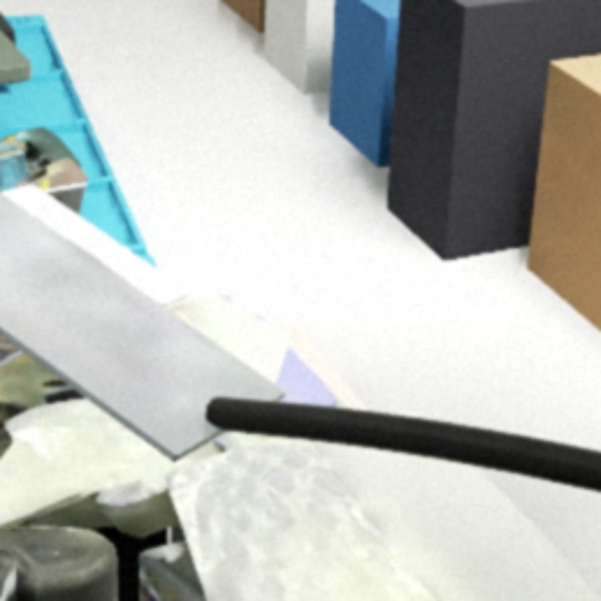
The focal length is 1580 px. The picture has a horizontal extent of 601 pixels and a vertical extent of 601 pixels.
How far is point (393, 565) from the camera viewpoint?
1.801 feet

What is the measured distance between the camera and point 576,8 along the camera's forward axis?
929 millimetres

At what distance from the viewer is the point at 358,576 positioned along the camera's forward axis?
54.5 centimetres

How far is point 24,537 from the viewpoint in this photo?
0.591 metres
